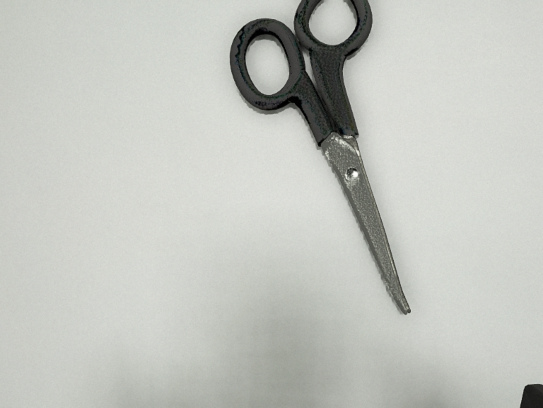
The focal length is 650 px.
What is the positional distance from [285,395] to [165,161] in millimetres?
106

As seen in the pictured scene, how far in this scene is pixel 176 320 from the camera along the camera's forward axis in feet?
0.891

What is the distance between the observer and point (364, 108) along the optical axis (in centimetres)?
23.1

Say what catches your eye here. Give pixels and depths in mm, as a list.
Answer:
- black scissors [324,71]: 230 mm

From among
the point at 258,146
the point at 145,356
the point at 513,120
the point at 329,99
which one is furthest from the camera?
the point at 145,356

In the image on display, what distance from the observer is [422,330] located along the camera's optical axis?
0.743ft

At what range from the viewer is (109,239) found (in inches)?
11.22

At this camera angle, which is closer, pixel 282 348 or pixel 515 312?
pixel 515 312

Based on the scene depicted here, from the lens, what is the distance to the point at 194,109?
0.860 ft

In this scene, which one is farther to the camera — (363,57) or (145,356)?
(145,356)

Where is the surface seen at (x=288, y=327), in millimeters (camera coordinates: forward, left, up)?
(249, -7, -47)

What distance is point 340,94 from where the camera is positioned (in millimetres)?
228

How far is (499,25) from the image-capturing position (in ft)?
0.689

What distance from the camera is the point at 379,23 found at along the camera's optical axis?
0.227 meters

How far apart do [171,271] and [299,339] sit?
62 mm

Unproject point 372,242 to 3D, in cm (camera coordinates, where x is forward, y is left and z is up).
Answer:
(22.7, -3.5, -1.4)

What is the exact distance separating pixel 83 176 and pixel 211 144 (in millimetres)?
67

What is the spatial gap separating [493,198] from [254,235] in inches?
3.57
